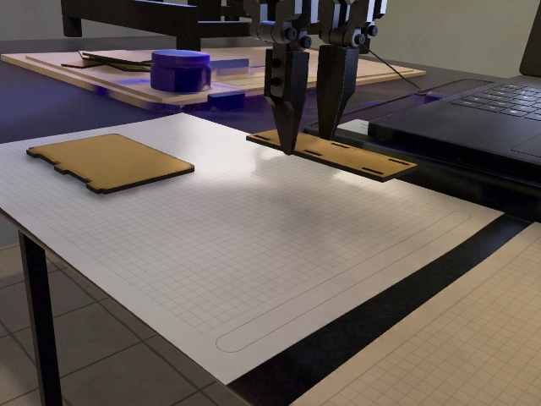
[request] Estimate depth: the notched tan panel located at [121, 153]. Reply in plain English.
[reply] Its depth is about 378 millimeters.
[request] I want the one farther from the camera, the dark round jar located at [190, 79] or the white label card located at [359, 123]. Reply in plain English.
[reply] The dark round jar is the more distant one.
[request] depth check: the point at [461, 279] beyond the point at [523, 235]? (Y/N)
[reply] N
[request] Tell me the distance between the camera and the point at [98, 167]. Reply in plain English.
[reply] About 348 millimeters.
